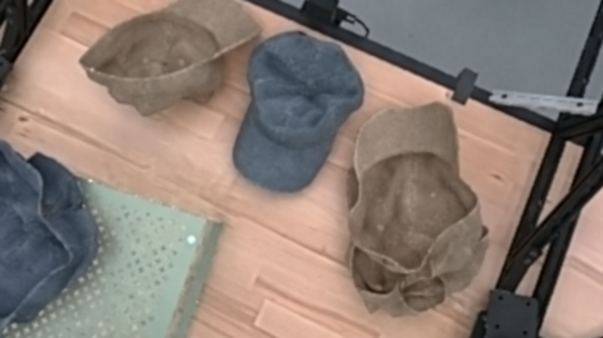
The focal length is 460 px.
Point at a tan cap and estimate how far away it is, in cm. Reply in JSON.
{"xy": [203, 16], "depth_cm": 77.4}
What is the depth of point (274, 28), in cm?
78.7
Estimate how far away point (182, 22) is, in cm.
77.6
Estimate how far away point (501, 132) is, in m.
0.755
